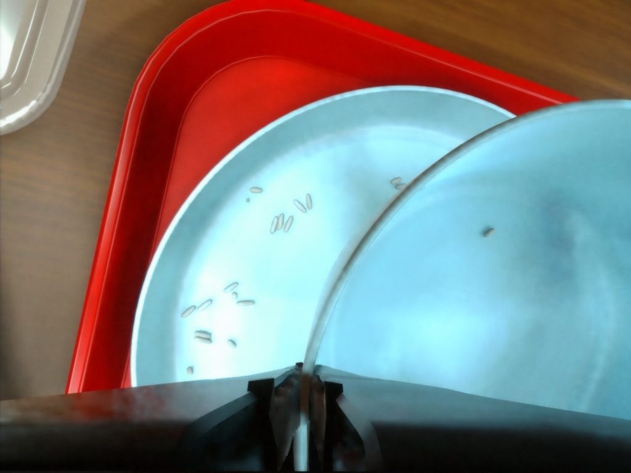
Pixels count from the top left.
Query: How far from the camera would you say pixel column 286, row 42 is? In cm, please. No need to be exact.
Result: Relative to the camera, pixel column 286, row 42 sits at a depth of 15 centimetres.
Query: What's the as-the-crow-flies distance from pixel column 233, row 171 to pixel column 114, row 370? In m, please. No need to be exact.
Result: In the real scene, pixel column 233, row 171 and pixel column 114, row 370 are separated by 0.08 metres, point to point.
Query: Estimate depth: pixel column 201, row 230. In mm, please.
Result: Measured from the camera, pixel column 201, row 230 is 151 millimetres away.
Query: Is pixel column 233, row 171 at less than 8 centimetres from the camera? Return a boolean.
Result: false
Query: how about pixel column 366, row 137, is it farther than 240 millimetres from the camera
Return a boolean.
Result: false
